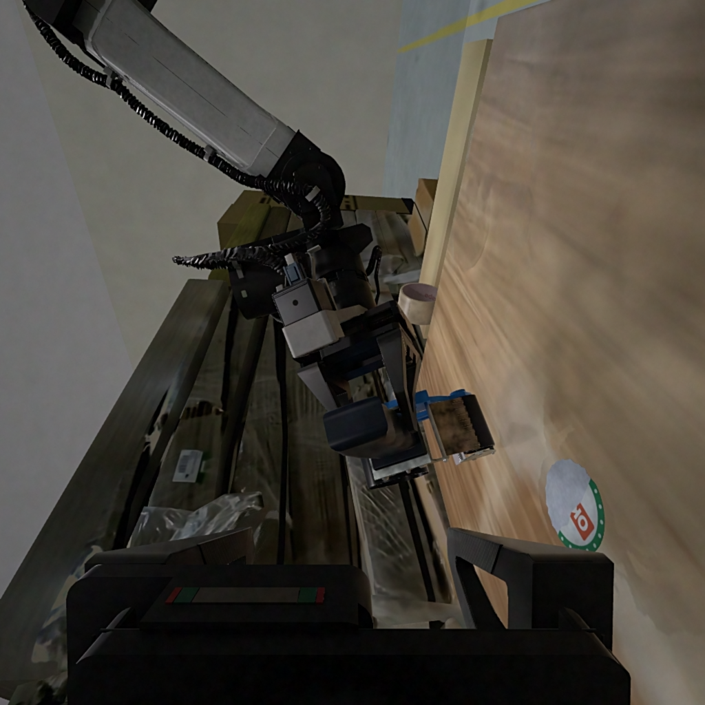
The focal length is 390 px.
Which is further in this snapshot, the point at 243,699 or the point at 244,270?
the point at 244,270

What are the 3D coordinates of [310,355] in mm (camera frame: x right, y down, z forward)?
(-37, 3, 342)

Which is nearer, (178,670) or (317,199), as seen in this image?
(178,670)

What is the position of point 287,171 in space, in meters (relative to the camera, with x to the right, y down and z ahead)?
(-0.056, -0.155, 0.333)

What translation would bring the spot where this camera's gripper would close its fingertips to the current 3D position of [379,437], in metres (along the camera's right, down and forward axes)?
(0.018, -0.028, 0.082)

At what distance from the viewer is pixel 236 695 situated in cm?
7.0

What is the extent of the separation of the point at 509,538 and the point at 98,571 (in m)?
0.119

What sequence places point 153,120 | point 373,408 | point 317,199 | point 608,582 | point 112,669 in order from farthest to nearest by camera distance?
point 153,120 → point 317,199 → point 373,408 → point 608,582 → point 112,669

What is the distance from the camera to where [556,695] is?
0.070m

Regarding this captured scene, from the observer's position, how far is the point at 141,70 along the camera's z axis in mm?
315

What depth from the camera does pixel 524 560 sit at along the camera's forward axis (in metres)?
0.101

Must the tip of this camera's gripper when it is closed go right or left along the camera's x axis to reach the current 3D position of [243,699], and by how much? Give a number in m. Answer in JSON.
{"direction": "left", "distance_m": 0.019}

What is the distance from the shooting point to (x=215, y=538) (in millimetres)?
130

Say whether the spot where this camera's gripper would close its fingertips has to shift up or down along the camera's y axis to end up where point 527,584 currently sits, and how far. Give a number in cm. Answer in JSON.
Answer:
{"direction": "up", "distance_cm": 2.4}

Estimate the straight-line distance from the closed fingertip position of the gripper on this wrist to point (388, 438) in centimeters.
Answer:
10.3

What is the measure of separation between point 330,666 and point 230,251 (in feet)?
0.837

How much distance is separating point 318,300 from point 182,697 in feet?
0.669

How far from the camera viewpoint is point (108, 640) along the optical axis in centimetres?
7.3

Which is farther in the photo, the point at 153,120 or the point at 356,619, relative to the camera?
the point at 153,120

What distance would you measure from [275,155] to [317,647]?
13.67 inches

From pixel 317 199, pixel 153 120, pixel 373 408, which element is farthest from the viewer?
pixel 153 120

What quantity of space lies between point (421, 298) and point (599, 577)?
70.7 centimetres

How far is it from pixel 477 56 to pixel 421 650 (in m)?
0.725

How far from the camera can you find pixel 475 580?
150 millimetres

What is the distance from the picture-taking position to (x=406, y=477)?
17.77 inches

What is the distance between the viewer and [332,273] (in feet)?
1.175

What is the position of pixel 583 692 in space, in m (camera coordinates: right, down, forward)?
(0.042, 0.062, 0.070)
